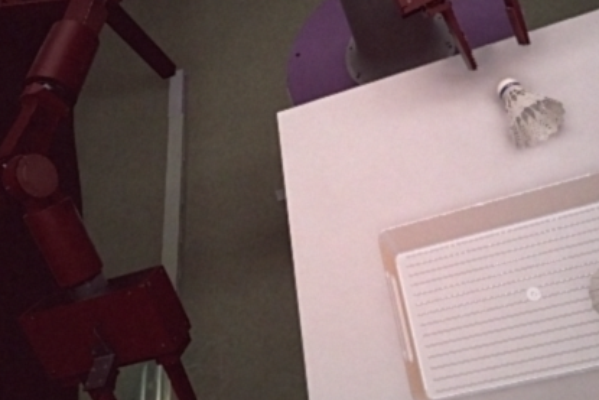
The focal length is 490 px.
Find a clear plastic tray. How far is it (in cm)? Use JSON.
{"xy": [503, 289], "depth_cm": 48.0}
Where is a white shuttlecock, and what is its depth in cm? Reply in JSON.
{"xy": [514, 88], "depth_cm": 55.2}
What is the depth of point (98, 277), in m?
0.53
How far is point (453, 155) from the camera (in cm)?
56.5
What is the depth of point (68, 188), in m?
1.54
